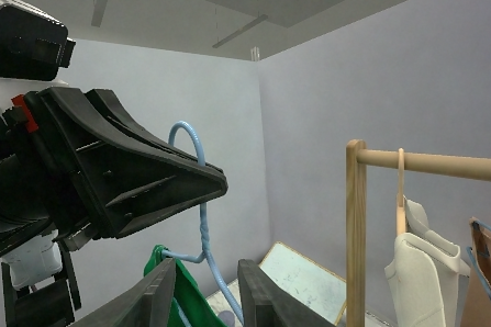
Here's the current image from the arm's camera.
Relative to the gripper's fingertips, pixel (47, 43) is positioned 4.5 inches left, 3.8 inches up and 3.6 inches forward.
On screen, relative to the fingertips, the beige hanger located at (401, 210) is higher.
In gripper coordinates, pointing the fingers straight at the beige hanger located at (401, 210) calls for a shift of 12.6 inches right and 6.3 inches down.
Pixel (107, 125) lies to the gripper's left.
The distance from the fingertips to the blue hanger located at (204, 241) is 1.8 inches.
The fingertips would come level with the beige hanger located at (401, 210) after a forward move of 7.5 inches.
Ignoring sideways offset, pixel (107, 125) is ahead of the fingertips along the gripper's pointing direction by 2.2 inches.
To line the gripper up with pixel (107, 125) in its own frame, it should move 2.7 inches left and 1.9 inches up.
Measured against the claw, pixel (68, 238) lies left.
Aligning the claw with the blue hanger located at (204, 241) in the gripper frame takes 0.2 inches left and 1.3 inches down.
